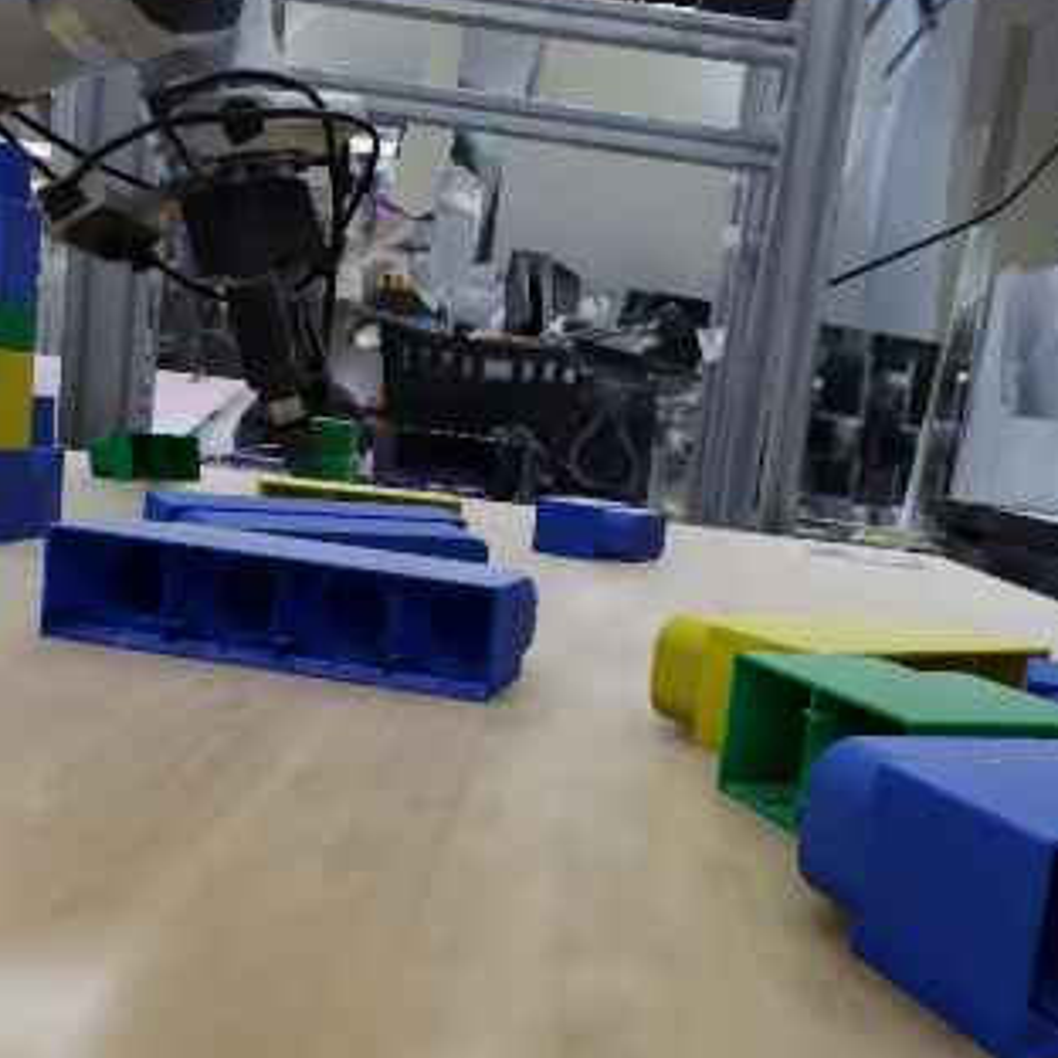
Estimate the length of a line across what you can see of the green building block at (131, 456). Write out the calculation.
Real size ≈ 7.3 cm
Opposite edges: (89, 456), (199, 456)
Size in pixels = 199 - 89 = 110 px
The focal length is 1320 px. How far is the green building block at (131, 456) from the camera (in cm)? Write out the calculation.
Distance from the camera = focal length · real size / size in pixels = 1320 · 7.3 / 110 = 87.6 cm
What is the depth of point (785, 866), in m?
0.24
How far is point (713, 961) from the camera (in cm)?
19.6
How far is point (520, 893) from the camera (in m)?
0.21
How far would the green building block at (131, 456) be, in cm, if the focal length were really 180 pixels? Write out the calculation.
Distance from the camera = focal length · real size / size in pixels = 180 · 7.3 / 110 = 11.9 cm
